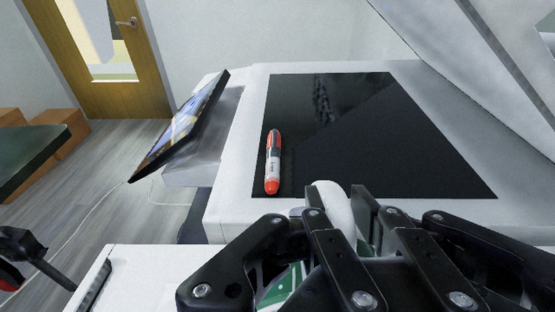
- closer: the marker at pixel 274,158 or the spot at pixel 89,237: the marker at pixel 274,158
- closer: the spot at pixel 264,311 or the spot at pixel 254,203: the spot at pixel 264,311
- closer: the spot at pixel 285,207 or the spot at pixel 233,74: the spot at pixel 285,207
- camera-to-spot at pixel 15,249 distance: 30 centimeters
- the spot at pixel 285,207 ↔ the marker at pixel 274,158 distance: 8 centimeters
